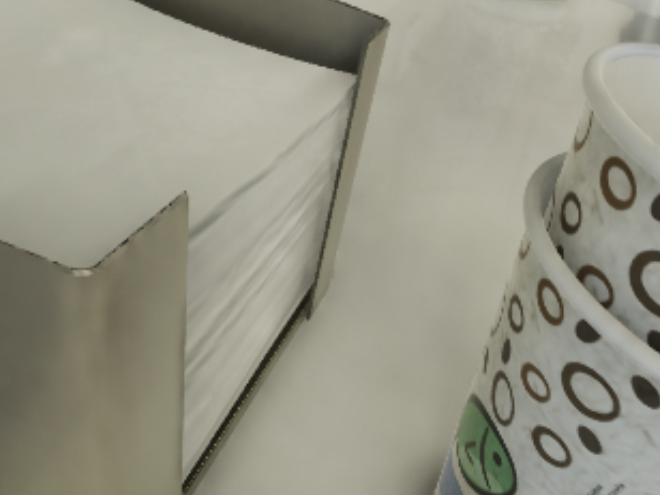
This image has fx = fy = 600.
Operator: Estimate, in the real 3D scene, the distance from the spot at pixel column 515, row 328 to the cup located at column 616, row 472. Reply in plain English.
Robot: My estimate is 33 mm.
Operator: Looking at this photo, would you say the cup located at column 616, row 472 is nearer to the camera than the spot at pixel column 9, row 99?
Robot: yep
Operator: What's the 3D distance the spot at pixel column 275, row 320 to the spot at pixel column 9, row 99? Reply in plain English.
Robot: About 94 mm, straight-line.
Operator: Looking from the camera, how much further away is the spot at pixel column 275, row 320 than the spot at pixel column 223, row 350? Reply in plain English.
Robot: 41 mm behind.
